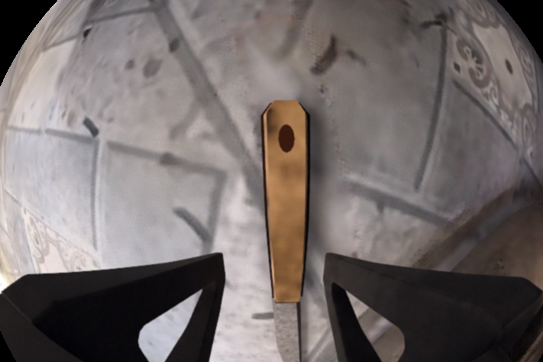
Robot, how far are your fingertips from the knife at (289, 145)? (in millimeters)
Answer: 52 mm
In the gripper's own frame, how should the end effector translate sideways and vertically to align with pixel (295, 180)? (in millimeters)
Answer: right by 9 mm / up by 37 mm
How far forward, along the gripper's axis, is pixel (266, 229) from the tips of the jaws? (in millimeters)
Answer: 13 mm
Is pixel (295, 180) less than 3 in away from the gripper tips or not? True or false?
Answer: true
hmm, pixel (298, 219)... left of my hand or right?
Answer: right
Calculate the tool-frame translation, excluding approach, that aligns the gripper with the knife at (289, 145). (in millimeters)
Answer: right by 6 mm / up by 51 mm
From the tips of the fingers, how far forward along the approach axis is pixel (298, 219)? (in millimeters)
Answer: 8 mm
